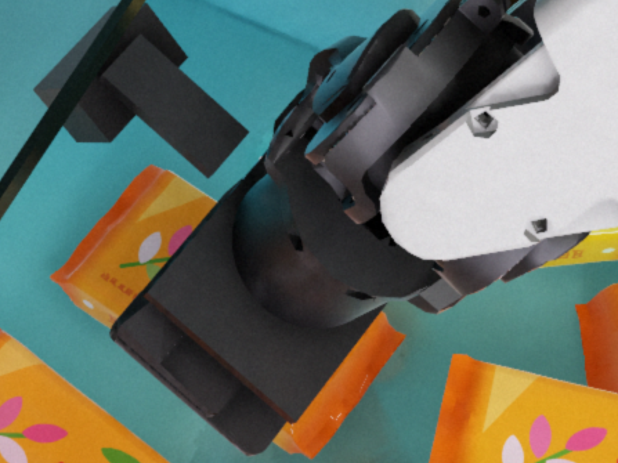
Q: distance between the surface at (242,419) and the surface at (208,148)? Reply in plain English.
distance from the surface at (242,419) to the surface at (208,148) is roughly 9.6 cm
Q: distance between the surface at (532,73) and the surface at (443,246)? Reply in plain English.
distance from the surface at (532,73) to the surface at (443,246) is roughly 4.9 cm
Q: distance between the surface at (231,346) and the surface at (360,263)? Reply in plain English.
distance from the surface at (231,346) to the surface at (360,263) is roughly 7.0 cm
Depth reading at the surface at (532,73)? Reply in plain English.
The depth of the surface at (532,73) is 37.6 cm.
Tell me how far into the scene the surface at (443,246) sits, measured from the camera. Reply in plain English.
The surface at (443,246) appears at a camera distance of 39.3 cm.
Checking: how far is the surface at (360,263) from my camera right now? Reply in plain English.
From the viewpoint of this photo, the surface at (360,263) is 47.2 cm away.
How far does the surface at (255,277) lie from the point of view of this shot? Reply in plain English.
The camera depth at the surface at (255,277) is 51.7 cm.
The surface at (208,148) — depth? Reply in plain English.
From the lens, the surface at (208,148) is about 51.9 cm away.
